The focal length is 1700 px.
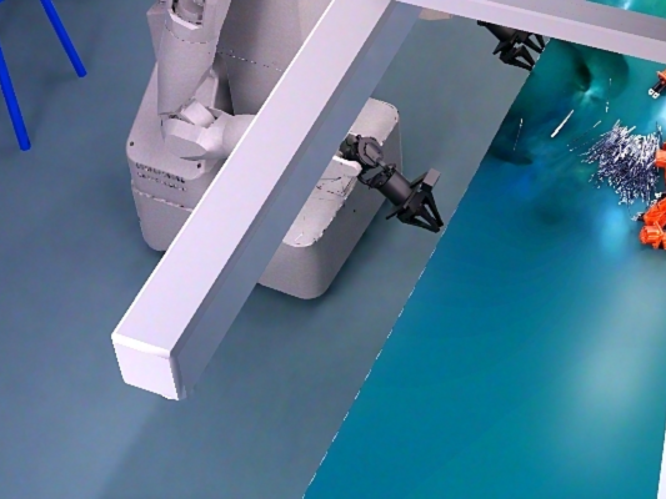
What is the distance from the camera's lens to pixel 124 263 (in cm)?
416.7

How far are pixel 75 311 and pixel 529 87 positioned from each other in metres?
1.30

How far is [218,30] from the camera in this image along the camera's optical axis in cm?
343.3

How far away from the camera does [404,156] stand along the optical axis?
4.34 m

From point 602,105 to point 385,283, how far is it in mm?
894

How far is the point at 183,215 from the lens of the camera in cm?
395.1

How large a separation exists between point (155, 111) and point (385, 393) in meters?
1.23

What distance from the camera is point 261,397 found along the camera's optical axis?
3869 mm

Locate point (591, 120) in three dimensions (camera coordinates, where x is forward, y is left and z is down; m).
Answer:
(3.333, -0.508, -0.254)

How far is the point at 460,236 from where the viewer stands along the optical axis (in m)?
3.16

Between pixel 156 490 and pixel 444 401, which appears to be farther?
pixel 156 490

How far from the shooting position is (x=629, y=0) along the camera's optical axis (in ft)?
11.67

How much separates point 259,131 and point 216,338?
232 millimetres

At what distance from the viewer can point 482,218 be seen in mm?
3184

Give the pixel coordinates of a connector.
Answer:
[652, 217]

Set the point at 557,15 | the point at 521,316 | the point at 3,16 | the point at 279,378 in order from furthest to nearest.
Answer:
the point at 3,16
the point at 279,378
the point at 521,316
the point at 557,15

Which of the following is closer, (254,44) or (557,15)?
(557,15)

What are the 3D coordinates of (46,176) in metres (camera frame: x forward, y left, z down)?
(4.386, 0.739, -0.189)
